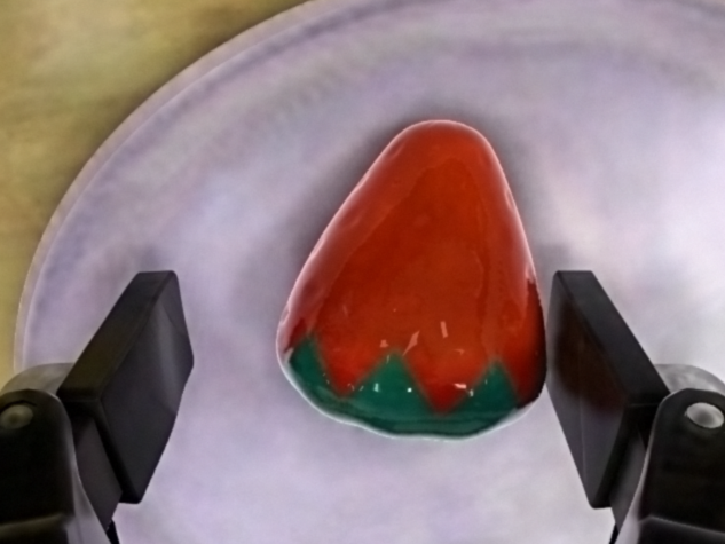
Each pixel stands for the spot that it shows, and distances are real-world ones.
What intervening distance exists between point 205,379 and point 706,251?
0.12 metres

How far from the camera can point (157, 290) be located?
0.09 meters

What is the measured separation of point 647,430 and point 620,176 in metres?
0.06

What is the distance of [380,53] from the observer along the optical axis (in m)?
0.10

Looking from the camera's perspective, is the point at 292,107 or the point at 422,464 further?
the point at 422,464

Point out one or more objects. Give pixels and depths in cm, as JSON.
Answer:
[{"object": "strawberry", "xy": [434, 229], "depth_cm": 8.3}]

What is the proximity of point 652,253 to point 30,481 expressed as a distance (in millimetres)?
118

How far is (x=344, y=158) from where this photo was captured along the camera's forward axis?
0.11 m

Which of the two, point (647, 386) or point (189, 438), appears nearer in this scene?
point (647, 386)

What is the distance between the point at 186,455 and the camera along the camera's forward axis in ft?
0.49

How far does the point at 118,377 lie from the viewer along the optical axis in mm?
74

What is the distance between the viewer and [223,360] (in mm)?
134

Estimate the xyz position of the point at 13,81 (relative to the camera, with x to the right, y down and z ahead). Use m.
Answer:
(-0.077, -0.040, 0.108)

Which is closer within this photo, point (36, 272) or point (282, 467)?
point (36, 272)

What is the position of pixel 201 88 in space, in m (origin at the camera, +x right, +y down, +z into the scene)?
(-0.025, -0.028, 0.086)

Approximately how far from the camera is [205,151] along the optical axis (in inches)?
4.25

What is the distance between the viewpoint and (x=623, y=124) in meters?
0.10

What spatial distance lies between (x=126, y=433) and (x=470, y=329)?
1.97 inches
